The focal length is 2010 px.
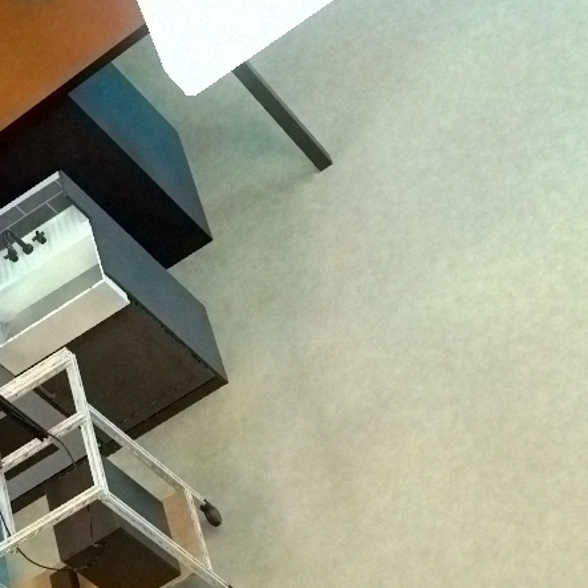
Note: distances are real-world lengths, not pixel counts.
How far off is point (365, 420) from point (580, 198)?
72.7cm

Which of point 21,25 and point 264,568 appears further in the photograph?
point 21,25

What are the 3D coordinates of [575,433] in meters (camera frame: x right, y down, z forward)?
(0.617, 0.306, 4.400)

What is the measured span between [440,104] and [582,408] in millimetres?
1065

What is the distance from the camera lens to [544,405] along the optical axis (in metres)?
4.482

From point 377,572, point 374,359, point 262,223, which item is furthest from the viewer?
point 262,223

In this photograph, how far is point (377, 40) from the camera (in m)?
5.399

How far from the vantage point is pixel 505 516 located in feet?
14.366

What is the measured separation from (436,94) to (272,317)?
71.6 centimetres

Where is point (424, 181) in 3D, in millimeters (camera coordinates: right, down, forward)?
(325, -281, 5038)

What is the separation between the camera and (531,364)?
4562mm

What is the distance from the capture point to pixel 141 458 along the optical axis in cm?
456.9

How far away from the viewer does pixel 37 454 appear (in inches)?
197.85

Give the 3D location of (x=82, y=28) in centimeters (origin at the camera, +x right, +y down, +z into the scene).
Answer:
(-50.8, -63.9, 487.5)

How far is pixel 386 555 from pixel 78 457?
0.969 meters

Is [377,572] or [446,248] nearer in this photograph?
[377,572]

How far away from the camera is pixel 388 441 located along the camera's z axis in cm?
465.9

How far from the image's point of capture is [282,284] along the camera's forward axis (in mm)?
5104

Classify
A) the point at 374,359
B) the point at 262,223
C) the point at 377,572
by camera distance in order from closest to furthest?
the point at 377,572
the point at 374,359
the point at 262,223

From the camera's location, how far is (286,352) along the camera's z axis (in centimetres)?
497.4

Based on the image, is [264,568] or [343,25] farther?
[343,25]

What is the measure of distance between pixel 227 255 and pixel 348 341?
1.745ft

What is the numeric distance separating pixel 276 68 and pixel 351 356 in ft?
3.455
